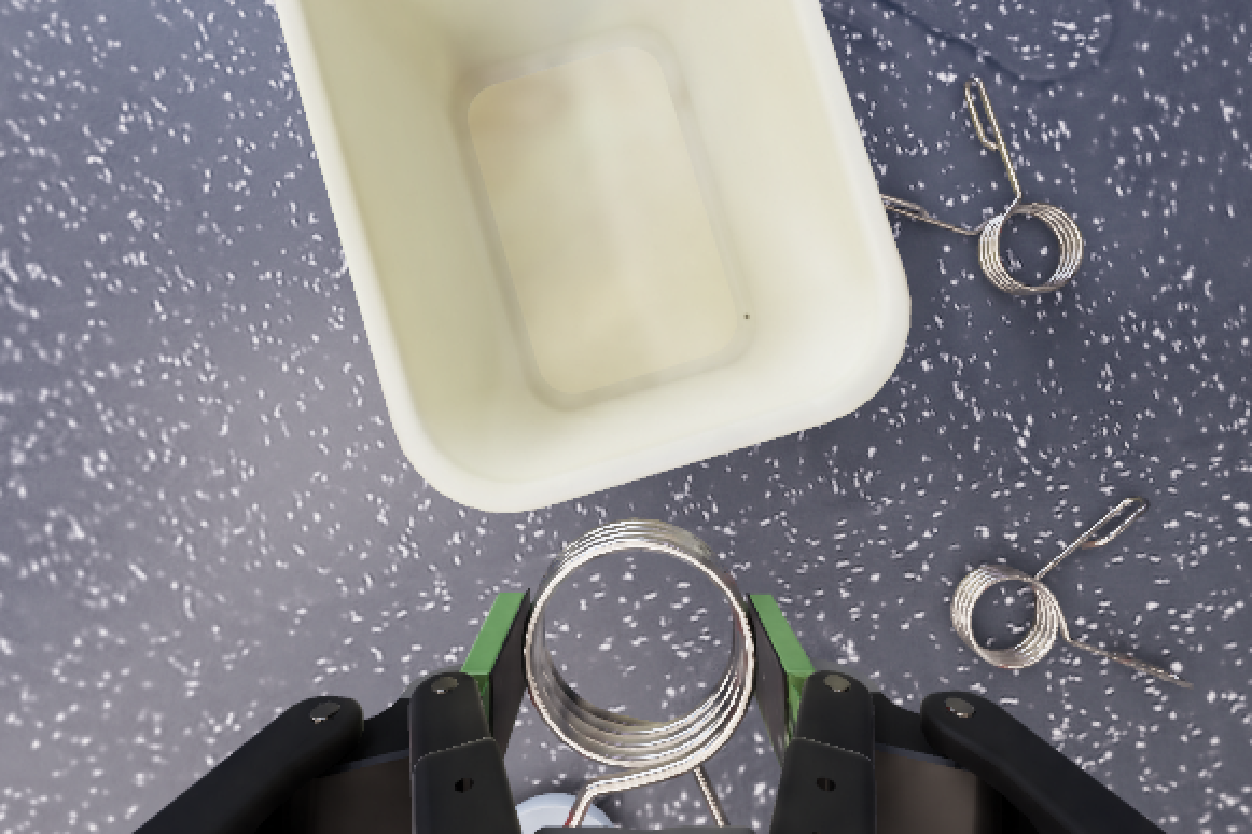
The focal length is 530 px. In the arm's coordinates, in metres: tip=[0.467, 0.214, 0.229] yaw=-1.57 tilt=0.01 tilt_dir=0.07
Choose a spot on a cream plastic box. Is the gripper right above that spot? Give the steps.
Cream plastic box: pixel (690, 287)
Spot straight below the gripper: (634, 475)
Gap right in the picture ≈ 0.036 m
Gap up in the picture ≈ 0.122 m
Picture right, in the arm's axes = (cos(yaw), sin(yaw)) = (cos(-1.57), sin(-1.57)) = (0.001, -1.000)
Picture up, in the arm's axes = (-sin(yaw), cos(yaw)) = (1.000, 0.001)
Move = gap right × picture right + gap up × picture up = 0.036 × (0.001, -1.000) + 0.122 × (1.000, 0.001) = (0.122, -0.036) m
Goal = tip + move = (0.467, 0.214) + (0.122, -0.036) = (0.589, 0.178) m
Distance to move = √(0.122² + (-0.036)²) = 0.127 m
Lined up (within 0.02 m)? 0.127 ≥ 0.02, so no
